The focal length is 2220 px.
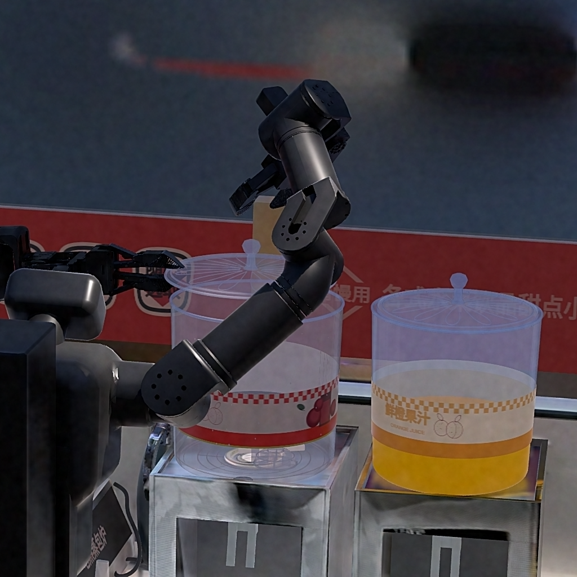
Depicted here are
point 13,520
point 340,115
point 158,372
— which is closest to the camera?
point 13,520

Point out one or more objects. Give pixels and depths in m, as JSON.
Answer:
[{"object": "orange juice tank", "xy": [461, 423], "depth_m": 3.716}, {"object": "black power cord", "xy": [120, 487], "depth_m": 4.250}]

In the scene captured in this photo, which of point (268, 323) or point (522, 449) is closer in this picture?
point (268, 323)

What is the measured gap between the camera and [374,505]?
12.302ft

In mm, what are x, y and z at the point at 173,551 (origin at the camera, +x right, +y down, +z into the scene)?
(-199, 453, 3829)

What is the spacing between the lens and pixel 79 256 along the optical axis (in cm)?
389.5

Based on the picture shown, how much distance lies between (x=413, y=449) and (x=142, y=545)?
720 mm

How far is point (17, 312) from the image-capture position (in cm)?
345.4

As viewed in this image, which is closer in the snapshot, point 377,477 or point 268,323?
point 268,323

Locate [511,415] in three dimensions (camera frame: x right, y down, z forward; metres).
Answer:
(0.377, 0.215, 3.747)

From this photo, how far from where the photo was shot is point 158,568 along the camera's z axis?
3841mm

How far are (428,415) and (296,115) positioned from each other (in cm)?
56.8

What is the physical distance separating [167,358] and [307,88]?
1.672 feet

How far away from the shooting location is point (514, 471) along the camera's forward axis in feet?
12.434

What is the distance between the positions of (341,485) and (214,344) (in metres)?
0.622

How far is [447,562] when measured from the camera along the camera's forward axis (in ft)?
12.944

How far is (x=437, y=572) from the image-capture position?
3781mm

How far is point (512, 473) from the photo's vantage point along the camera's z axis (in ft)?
12.425
